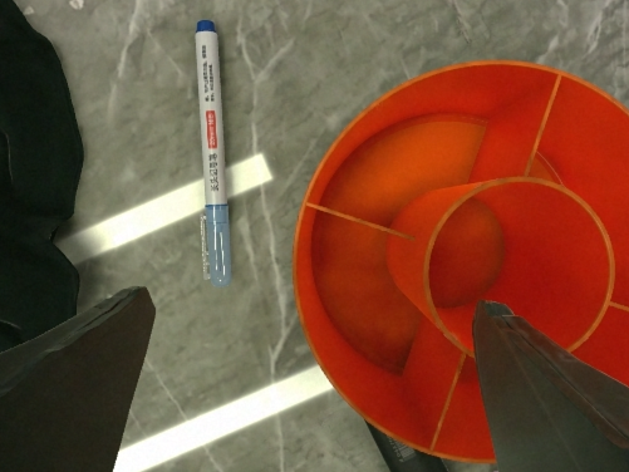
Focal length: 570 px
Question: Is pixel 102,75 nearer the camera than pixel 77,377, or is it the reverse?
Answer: Pixel 77,377

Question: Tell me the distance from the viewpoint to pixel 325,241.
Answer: 0.280 m

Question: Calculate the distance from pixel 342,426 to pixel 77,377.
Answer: 0.221 m

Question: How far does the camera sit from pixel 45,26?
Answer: 0.294 m

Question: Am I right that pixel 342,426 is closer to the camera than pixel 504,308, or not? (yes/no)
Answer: No

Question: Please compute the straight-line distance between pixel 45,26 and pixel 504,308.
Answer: 0.274 m

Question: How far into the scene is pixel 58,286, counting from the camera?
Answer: 0.265 m

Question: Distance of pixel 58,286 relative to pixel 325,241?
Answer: 0.128 m

